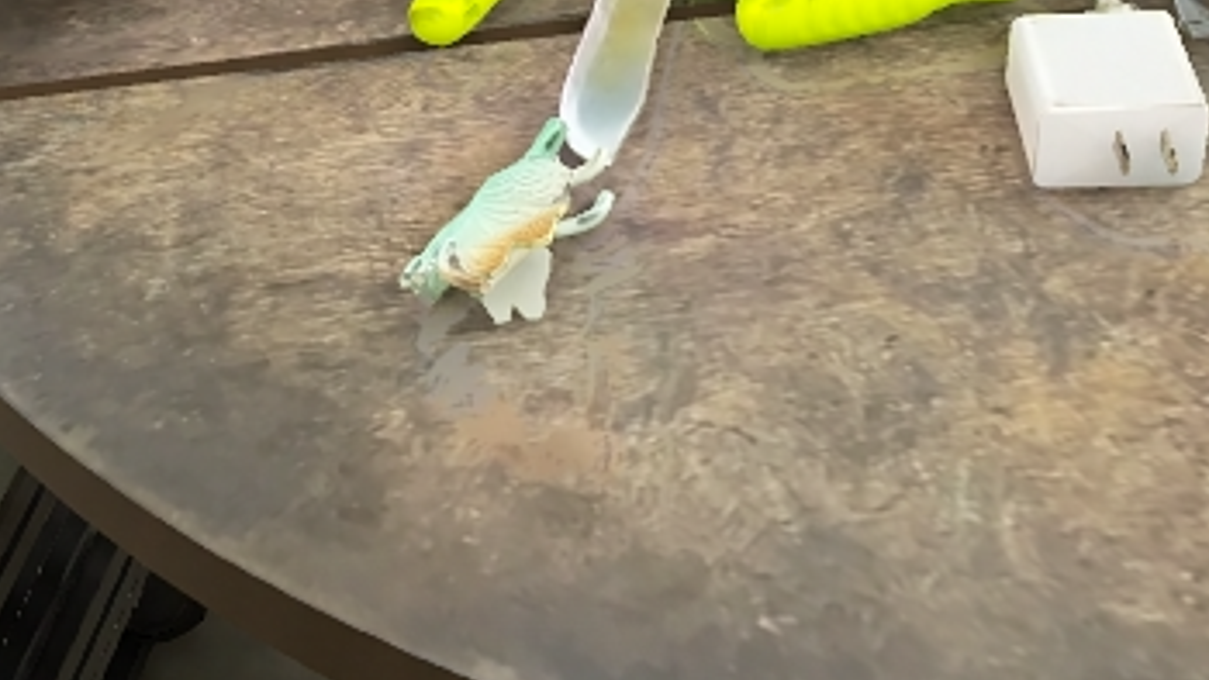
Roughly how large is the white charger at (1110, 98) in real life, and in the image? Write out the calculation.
Real span ≈ 5.5 cm
Edges: (1012, 98), (1205, 98)
Apparent span = 1205 − 1012 = 193 px
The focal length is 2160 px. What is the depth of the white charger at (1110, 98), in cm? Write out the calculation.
Depth = focal length × real span / apparent span = 2160 × 5.5 / 193 = 61.6 cm
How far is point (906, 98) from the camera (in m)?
0.67
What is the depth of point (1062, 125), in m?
0.61
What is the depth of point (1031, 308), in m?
0.59
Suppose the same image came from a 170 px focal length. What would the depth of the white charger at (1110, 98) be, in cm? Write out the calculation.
Depth = focal length × real span / apparent span = 170 × 5.5 / 193 = 4.8 cm
